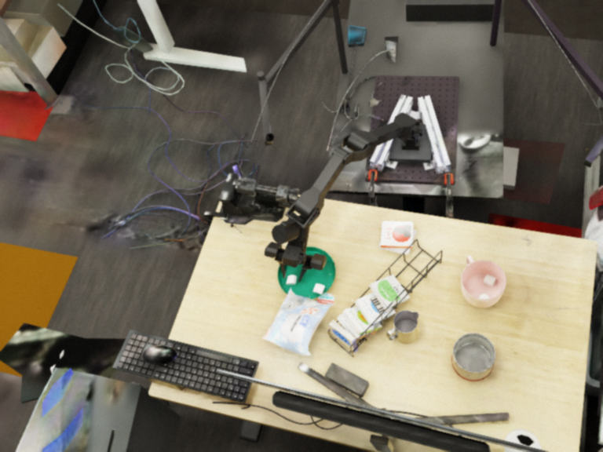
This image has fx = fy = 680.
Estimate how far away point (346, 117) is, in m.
2.491
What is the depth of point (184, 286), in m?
3.066
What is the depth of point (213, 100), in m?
3.566
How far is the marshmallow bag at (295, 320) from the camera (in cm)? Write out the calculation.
Real span ≈ 12.5 cm
Endpoints: (278, 313), (315, 329)
Apparent span = √((315 - 278)² + (329 - 313)²) = 40 px
Depth = focal length · real span / apparent span = 680 · 12.5 / 40 = 212.5 cm
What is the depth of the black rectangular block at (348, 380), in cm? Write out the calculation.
Real span ≈ 12.6 cm
Endpoints: (327, 369), (366, 390)
Apparent span = √((366 - 327)² + (390 - 369)²) = 44 px
Depth = focal length · real span / apparent span = 680 · 12.6 / 44 = 194.7 cm
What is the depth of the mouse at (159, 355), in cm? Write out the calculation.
Real span ≈ 10.3 cm
Endpoints: (142, 355), (177, 355)
Apparent span = 177 - 142 = 35 px
Depth = focal length · real span / apparent span = 680 · 10.3 / 35 = 200.1 cm
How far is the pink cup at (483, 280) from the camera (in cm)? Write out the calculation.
Real span ≈ 13.9 cm
Endpoints: (476, 306), (489, 261)
Apparent span = √((489 - 476)² + (306 - 261)²) = 47 px
Depth = focal length · real span / apparent span = 680 · 13.9 / 47 = 201.1 cm
